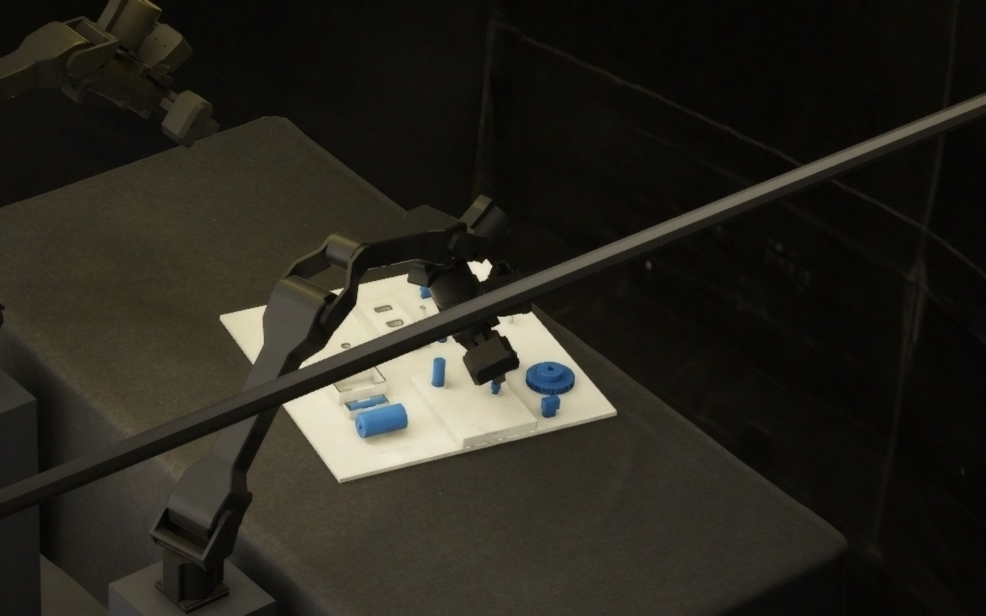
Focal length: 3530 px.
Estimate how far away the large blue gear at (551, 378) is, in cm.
453.9
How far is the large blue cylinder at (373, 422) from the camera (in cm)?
431.4
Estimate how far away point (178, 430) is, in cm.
259.7
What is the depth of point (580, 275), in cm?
281.5
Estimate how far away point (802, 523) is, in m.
4.306
